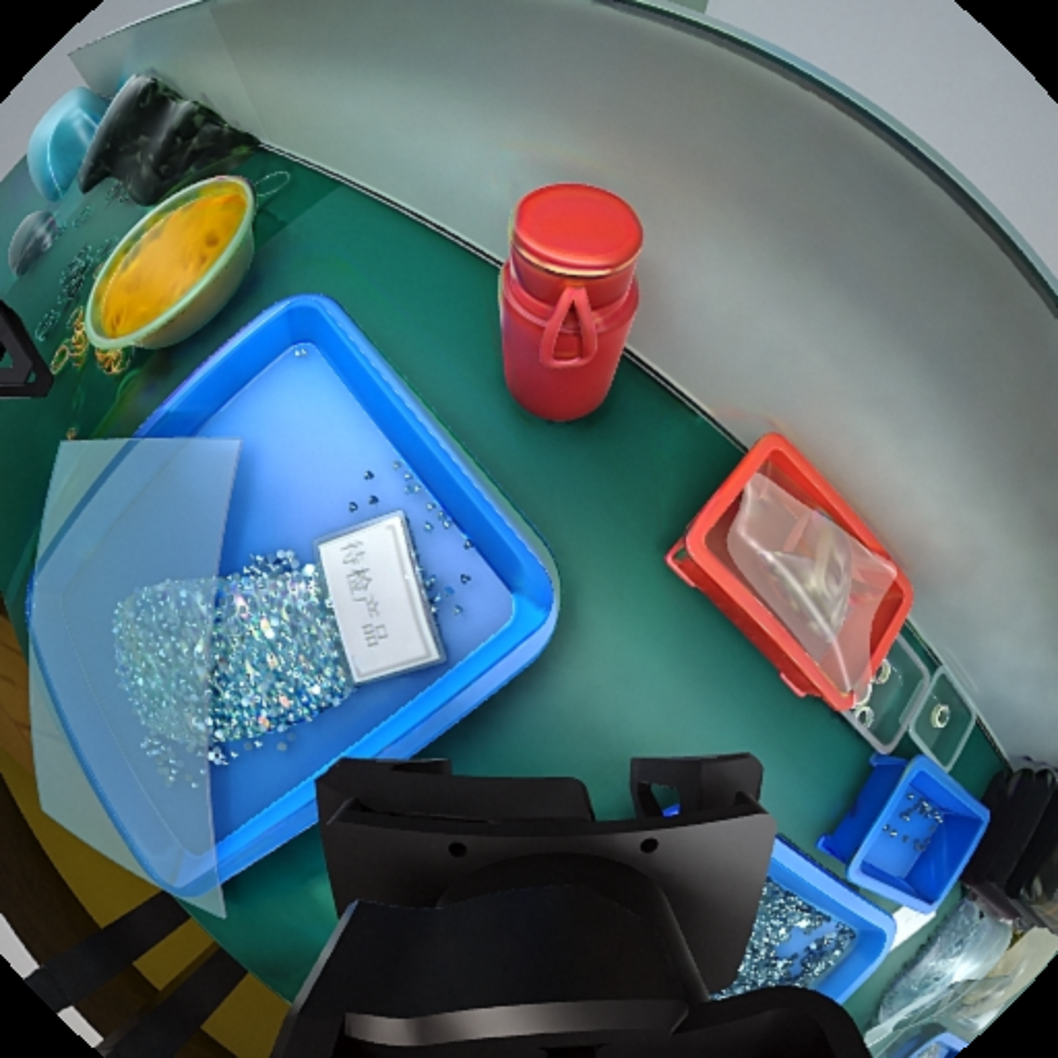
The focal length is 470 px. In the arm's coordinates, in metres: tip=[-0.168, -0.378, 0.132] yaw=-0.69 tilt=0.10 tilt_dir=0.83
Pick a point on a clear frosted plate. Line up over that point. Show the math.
Clear frosted plate: pixel (98, 563)
Spot straight below the gripper: (537, 731)
Gap right in the picture ≈ -0.321 m
Gap up in the picture ≈ 0.089 m
Picture right, in the arm's axes = (cos(yaw), sin(yaw)) = (cos(-0.69), sin(-0.69)) = (0.771, -0.637)
Picture up, in the arm's axes = (-sin(yaw), cos(yaw)) = (0.637, 0.771)
Move = gap right × picture right + gap up × picture up = -0.321 × (0.771, -0.637) + 0.089 × (0.637, 0.771) = (-0.191, 0.273) m
Target = tip + move = (-0.168, -0.378) + (-0.191, 0.273) = (-0.359, -0.105) m
Distance to move = √((-0.191)² + 0.273²) = 0.333 m
Lined up to begin with (within 0.02 m)? 0.333 ≥ 0.02, so no
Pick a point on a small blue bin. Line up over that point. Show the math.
Small blue bin: pixel (959, 835)
Spot straight below the gripper: (537, 731)
Gap right in the picture ≈ 0.344 m
Gap up in the picture ≈ -0.137 m
Picture right, in the arm's axes = (cos(yaw), sin(yaw)) = (cos(-0.69), sin(-0.69)) = (0.771, -0.637)
Picture up, in the arm's axes = (-sin(yaw), cos(yaw)) = (0.637, 0.771)
Move = gap right × picture right + gap up × picture up = 0.344 × (0.771, -0.637) + (-0.137) × (0.637, 0.771) = (0.178, -0.325) m
Target = tip + move = (-0.168, -0.378) + (0.178, -0.325) = (0.010, -0.703) m
Distance to move = √(0.178² + (-0.325)²) = 0.371 m
Lined up to begin with (within 0.02 m)? 0.371 ≥ 0.02, so no
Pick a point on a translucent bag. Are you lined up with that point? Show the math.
Translucent bag: pixel (808, 598)
Spot straight below the gripper: (537, 731)
Gap right in the picture ≈ 0.152 m
Gap up in the picture ≈ 0.074 m
Picture right, in the arm's axes = (cos(yaw), sin(yaw)) = (cos(-0.69), sin(-0.69)) = (0.771, -0.637)
Picture up, in the arm's axes = (-sin(yaw), cos(yaw)) = (0.637, 0.771)
Move = gap right × picture right + gap up × picture up = 0.152 × (0.771, -0.637) + 0.074 × (0.637, 0.771) = (0.164, -0.040) m
Target = tip + move = (-0.168, -0.378) + (0.164, -0.040) = (-0.004, -0.418) m
Distance to move = √(0.164² + (-0.040)²) = 0.169 m
Lined up (within 0.02 m)? 0.169 ≥ 0.02, so no
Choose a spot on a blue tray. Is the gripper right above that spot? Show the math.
Blue tray: pixel (792, 877)
Spot straight below the gripper: (537, 731)
Gap right in the picture ≈ 0.167 m
Gap up in the picture ≈ -0.115 m
Picture right, in the arm's axes = (cos(yaw), sin(yaw)) = (cos(-0.69), sin(-0.69)) = (0.771, -0.637)
Picture up, in the arm's axes = (-sin(yaw), cos(yaw)) = (0.637, 0.771)
Move = gap right × picture right + gap up × picture up = 0.167 × (0.771, -0.637) + (-0.115) × (0.637, 0.771) = (0.056, -0.195) m
Target = tip + move = (-0.168, -0.378) + (0.056, -0.195) = (-0.112, -0.573) m
Distance to move = √(0.056² + (-0.195)²) = 0.203 m
Lined up (within 0.02 m)? 0.203 ≥ 0.02, so no
